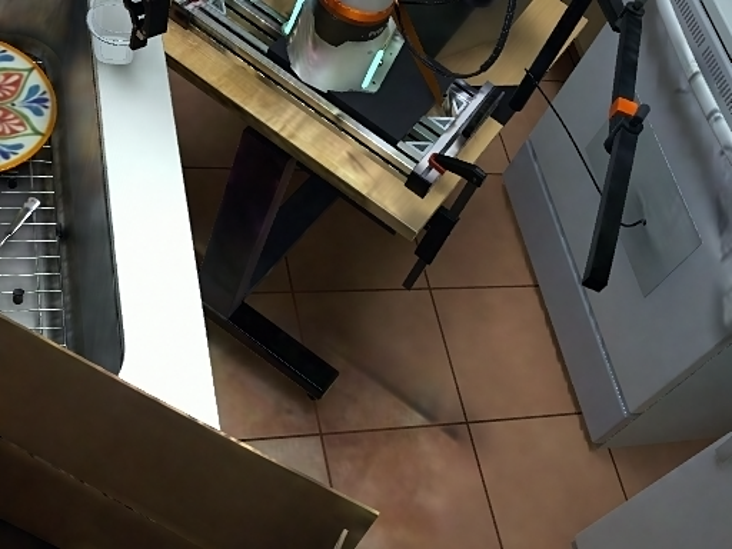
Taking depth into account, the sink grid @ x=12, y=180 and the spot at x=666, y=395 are 1.35 meters apart.
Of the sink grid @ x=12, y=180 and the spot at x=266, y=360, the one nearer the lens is the sink grid @ x=12, y=180.
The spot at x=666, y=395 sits 2.05 meters from the camera.
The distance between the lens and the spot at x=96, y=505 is 0.82 meters.
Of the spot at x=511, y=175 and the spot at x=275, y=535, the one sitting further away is the spot at x=511, y=175.
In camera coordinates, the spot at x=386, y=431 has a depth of 2.14 meters.
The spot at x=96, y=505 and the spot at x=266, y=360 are 1.23 meters apart.
